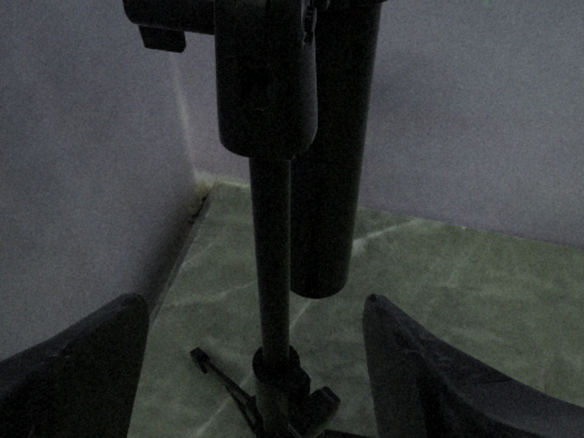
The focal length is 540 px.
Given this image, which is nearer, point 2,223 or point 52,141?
point 2,223

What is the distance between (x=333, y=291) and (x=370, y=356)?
0.436ft

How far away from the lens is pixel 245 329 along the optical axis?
1.318 feet

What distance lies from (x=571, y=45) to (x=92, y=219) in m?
0.33

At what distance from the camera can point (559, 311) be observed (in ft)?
1.35

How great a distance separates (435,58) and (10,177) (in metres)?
0.28

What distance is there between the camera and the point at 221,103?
0.357 feet

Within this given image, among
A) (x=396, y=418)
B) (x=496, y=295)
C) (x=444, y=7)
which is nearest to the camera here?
(x=396, y=418)

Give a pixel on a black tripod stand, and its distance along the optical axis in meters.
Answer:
(278, 71), 0.100 meters

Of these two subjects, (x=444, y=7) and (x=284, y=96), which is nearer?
(x=284, y=96)

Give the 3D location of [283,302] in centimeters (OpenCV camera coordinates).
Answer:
(-0.3, 2.6, 17.1)

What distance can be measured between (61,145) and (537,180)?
1.128 ft

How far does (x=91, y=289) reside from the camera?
1.229 feet

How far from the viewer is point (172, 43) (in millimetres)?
110

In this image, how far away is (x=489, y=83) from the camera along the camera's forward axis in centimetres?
38.4

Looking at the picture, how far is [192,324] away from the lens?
0.40m

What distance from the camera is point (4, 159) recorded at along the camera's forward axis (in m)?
0.27

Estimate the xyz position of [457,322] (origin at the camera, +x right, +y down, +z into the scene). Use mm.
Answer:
(123, 77, 406)
